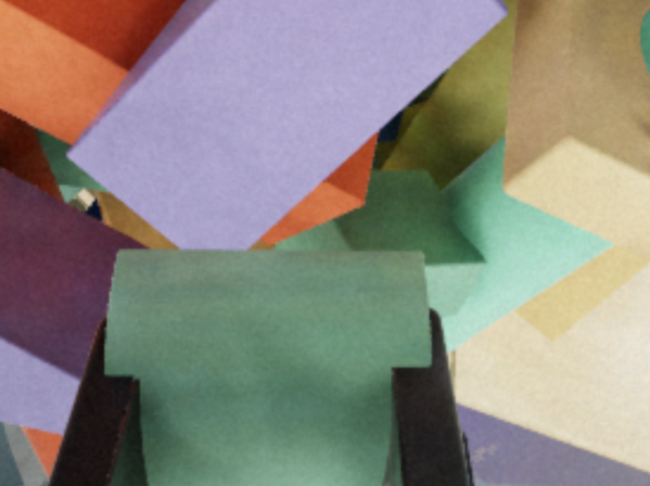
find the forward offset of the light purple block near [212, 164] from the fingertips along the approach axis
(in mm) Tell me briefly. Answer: 62 millimetres forward.
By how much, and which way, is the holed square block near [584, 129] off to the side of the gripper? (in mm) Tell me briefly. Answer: Looks like 54 millimetres to the right.
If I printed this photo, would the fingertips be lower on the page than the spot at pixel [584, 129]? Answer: Yes.
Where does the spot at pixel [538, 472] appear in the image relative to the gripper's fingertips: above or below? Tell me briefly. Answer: The spot at pixel [538, 472] appears below the gripper's fingertips in the image.
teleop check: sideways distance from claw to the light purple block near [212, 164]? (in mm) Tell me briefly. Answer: About 14 millimetres to the left.
